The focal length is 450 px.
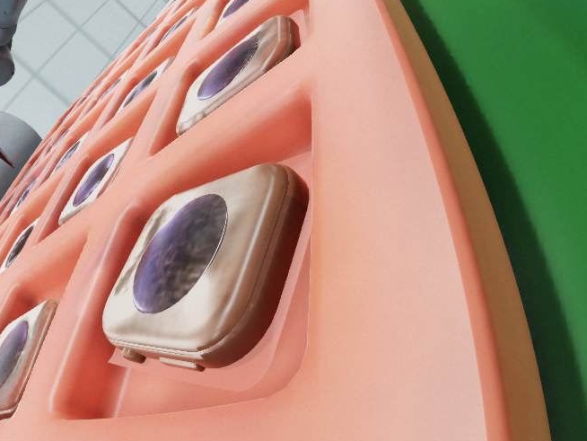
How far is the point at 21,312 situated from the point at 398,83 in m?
0.147

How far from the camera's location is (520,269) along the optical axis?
0.062m

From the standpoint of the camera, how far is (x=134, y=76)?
0.238 meters

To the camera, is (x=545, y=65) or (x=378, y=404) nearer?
(x=378, y=404)

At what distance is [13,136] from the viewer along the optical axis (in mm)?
487

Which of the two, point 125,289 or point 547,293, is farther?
point 125,289

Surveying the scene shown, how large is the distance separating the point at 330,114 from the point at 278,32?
6.2cm

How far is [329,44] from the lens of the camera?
3.18 inches

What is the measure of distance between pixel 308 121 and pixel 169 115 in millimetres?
65

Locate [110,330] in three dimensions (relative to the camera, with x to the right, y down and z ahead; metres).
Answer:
(-0.034, 0.022, 0.079)

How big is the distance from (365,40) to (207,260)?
0.046 metres

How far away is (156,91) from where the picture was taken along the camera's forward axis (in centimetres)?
16.2

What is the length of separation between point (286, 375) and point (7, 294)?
127mm

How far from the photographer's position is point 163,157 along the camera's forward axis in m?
0.106

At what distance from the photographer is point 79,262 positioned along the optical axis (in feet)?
0.337

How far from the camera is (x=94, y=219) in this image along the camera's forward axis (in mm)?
115

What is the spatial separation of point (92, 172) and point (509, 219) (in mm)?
145

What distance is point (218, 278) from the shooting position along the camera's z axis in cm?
6.6

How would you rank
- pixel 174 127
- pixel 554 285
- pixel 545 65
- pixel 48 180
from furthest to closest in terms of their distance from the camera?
1. pixel 48 180
2. pixel 174 127
3. pixel 545 65
4. pixel 554 285

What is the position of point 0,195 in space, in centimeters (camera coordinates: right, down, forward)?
(-34.8, -1.8, 45.1)

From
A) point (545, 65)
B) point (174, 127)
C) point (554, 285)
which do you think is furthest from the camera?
point (174, 127)

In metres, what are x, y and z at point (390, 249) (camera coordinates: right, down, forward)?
(0.010, 0.003, 0.044)

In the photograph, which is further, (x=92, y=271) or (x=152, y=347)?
(x=92, y=271)
